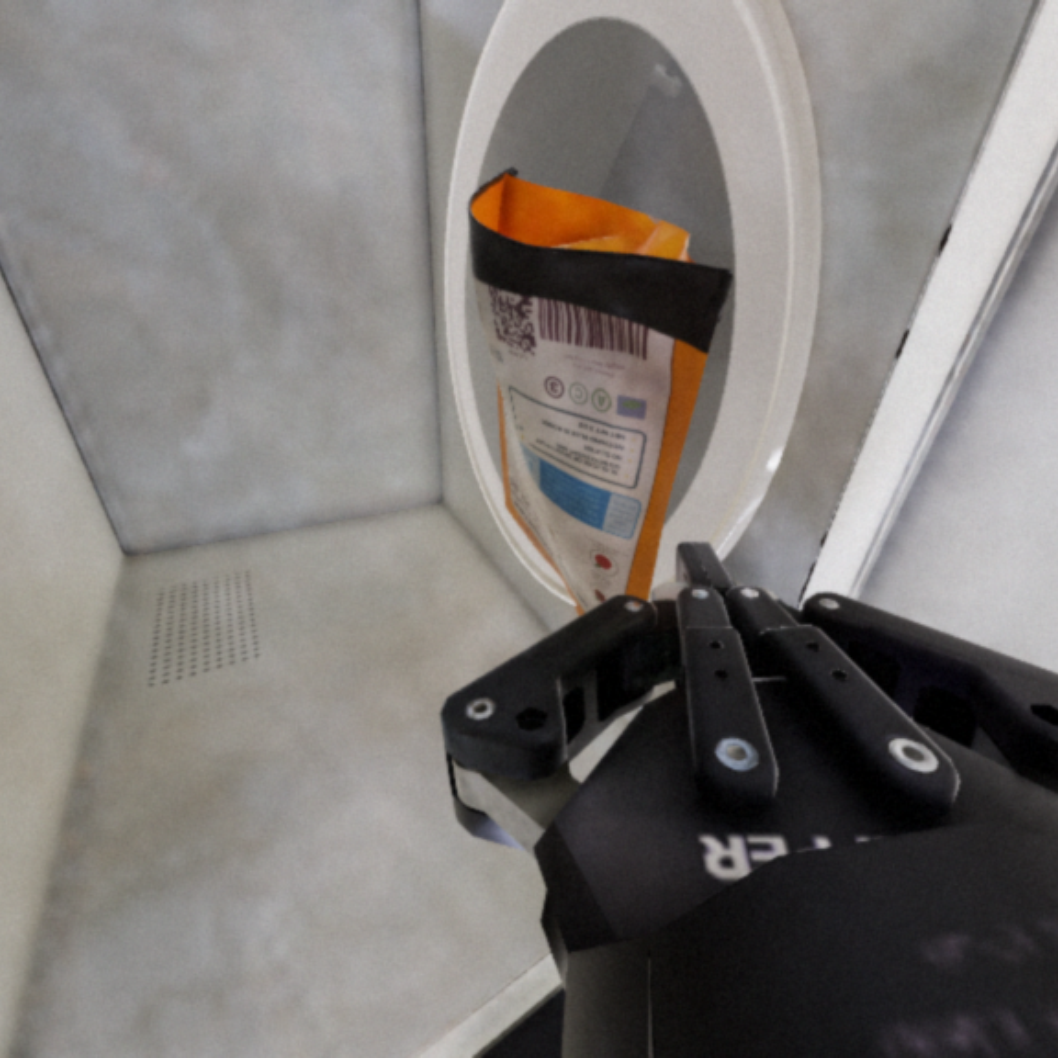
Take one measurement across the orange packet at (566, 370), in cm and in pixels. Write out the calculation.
Real size ≈ 17.4 cm
Edges: (523, 530), (611, 203)
Size in pixels = √((611 - 523)² + (530 - 203)²) = 339 px
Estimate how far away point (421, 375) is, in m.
0.379
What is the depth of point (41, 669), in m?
0.191
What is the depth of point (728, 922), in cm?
4.0
